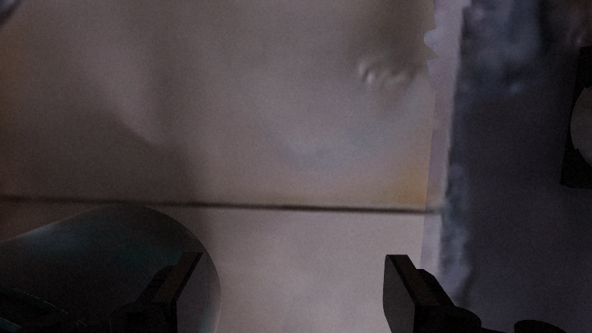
- What's the forward offset of the spot at pixel (80, 271) from the fingertips along the tool axis?
- 18.7 cm
- would 8.5 cm of forward travel leave the gripper short of the spot at pixel (55, 266)
Yes or no?
- yes
- From the tips of the fingers, how far forward along the approach axis is the spot at pixel (55, 252)?
- 20.7 cm
